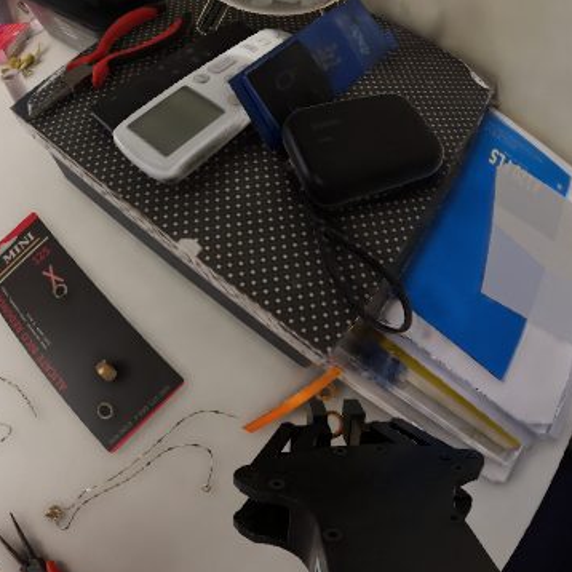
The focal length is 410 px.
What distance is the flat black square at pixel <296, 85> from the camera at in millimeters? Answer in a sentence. In camera coordinates, the flat black square at pixel <296, 85> has a depth of 225 mm.
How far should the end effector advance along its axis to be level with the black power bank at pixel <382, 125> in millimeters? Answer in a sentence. Moving straight along its axis, the tool tip reaches the level of the black power bank after 30 mm.
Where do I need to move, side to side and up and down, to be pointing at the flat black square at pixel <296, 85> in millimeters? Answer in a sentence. Centering the claw on the flat black square at pixel <296, 85> means moving it 13 mm left and 175 mm up.
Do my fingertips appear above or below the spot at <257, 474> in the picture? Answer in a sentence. The fingertips appear above the spot at <257, 474> in the picture.
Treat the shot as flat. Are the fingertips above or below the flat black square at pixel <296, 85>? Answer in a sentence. In the shot, the fingertips are below the flat black square at pixel <296, 85>.
